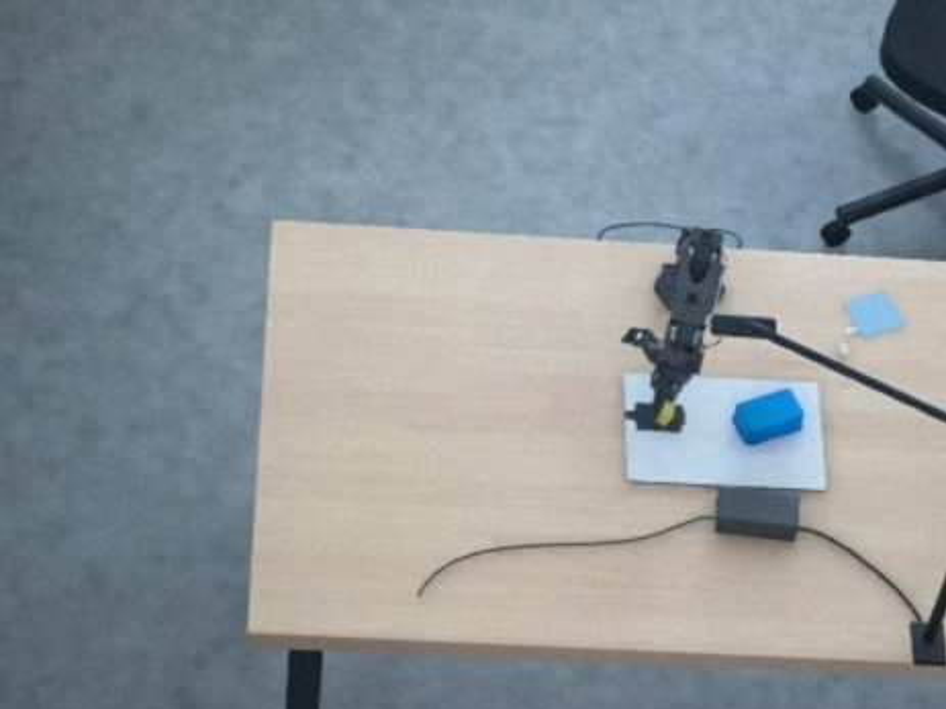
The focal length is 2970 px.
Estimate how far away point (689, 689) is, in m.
5.113
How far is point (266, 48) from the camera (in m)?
5.840
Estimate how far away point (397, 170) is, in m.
5.702
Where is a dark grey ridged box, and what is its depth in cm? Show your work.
Location: (781, 511)
Opposite edges: (715, 508), (798, 518)
Size in pixels = sqrt((798 - 715)^2 + (518 - 508)^2) = 84 px
True size ≈ 12.4 cm
Distance from the camera = focal length * true size / size in pixels = 2970 * 12.4 / 84 = 438.4 cm
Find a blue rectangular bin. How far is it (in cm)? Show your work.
Location: (779, 413)
Opposite edges: (735, 427), (800, 407)
Size in pixels = sqrt((800 - 735)^2 + (427 - 407)^2) = 68 px
True size ≈ 10.3 cm
Distance from the camera = focal length * true size / size in pixels = 2970 * 10.3 / 68 = 449.9 cm
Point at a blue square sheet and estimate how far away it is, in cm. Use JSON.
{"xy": [883, 315], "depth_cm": 466.8}
